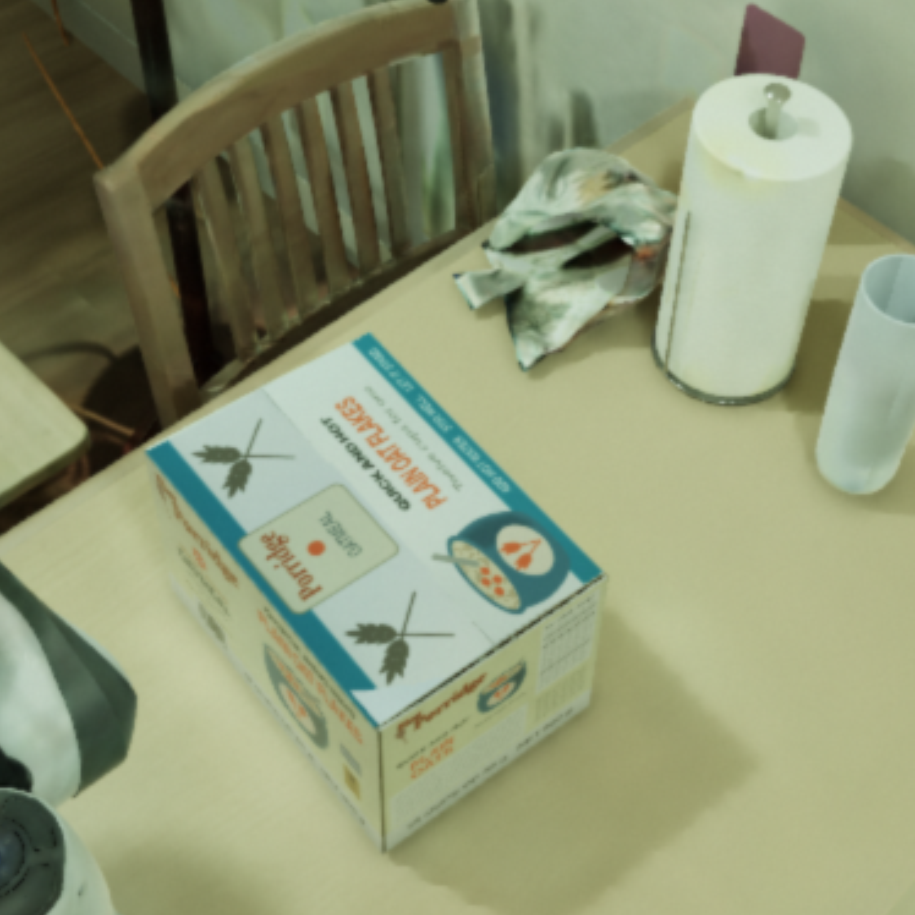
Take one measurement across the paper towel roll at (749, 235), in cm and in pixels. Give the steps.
Actual size: about 13.3 cm
Edges: (675, 222), (824, 249)
Size in pixels = sqrt((824 - 675)^2 + (249 - 222)^2) = 151 px
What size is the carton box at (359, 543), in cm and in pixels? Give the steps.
Actual size: about 34.3 cm
Edges: (242, 396), (523, 750)
Size in pixels = sqrt((523 - 242)^2 + (750 - 396)^2) = 452 px
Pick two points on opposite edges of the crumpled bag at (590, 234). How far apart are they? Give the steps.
Actual size: about 20.0 cm
Edges: (511, 337), (640, 172)
Size in pixels = sqrt((640 - 511)^2 + (337 - 172)^2) = 209 px
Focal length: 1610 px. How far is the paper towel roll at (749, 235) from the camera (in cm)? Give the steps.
Distance = focal length * actual size / size in pixels = 1610 * 13.3 / 151 = 141.8 cm
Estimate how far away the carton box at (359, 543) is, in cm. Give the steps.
Distance = focal length * actual size / size in pixels = 1610 * 34.3 / 452 = 122.2 cm
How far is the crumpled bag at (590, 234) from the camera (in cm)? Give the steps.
Distance = focal length * actual size / size in pixels = 1610 * 20.0 / 209 = 154.1 cm
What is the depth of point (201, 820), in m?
1.190
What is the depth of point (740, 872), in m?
1.213
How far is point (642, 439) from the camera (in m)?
1.479
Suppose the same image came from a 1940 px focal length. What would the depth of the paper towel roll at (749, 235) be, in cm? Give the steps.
Distance = focal length * actual size / size in pixels = 1940 * 13.3 / 151 = 170.9 cm
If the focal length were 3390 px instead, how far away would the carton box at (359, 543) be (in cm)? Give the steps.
Distance = focal length * actual size / size in pixels = 3390 * 34.3 / 452 = 257.2 cm
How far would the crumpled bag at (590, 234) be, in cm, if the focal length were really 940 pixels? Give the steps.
Distance = focal length * actual size / size in pixels = 940 * 20.0 / 209 = 90.0 cm
